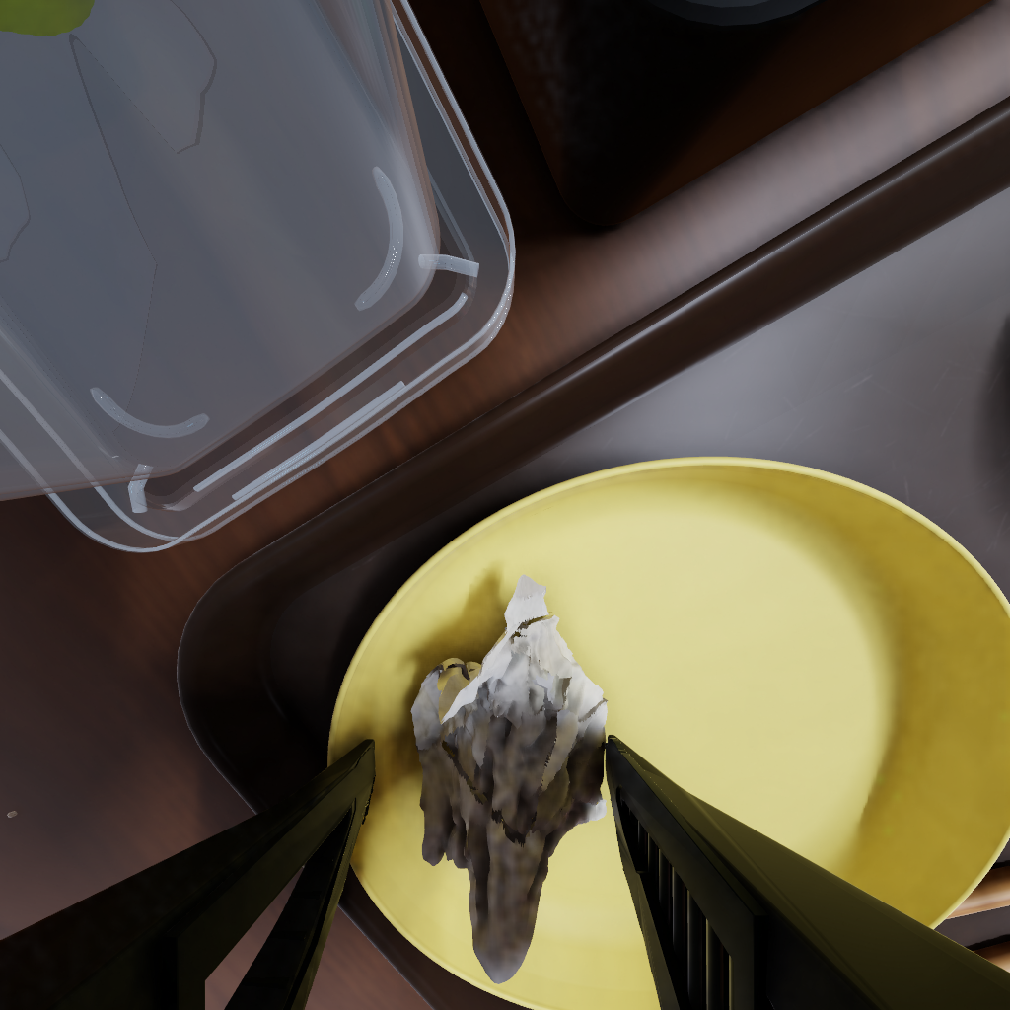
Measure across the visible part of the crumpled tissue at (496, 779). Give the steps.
True size ~ 5.4 cm
Opposite edges: (422, 785), (603, 772)
Size in the image = sqrt((603 - 422)**2 + (785 - 772)**2) = 181 px
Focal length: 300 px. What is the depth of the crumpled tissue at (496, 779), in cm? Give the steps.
Depth = focal length * true size / size in the image = 300 * 5.4 / 181 = 9.0 cm
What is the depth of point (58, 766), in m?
0.117
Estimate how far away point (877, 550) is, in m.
0.079
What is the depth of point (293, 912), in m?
0.063
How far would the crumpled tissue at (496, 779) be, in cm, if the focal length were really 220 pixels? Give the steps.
Depth = focal length * true size / size in the image = 220 * 5.4 / 181 = 6.6 cm
